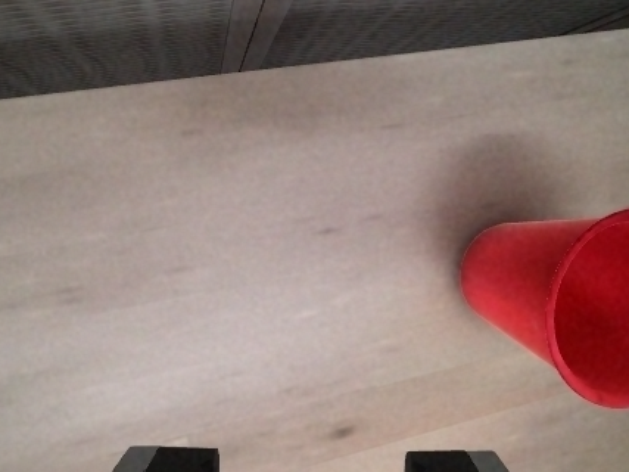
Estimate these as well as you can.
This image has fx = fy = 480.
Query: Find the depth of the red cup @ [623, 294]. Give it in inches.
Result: around 8.7 inches
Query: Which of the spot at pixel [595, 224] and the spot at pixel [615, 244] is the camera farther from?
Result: the spot at pixel [615, 244]
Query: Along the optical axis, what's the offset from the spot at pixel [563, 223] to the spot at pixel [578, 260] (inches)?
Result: around 1.6 inches
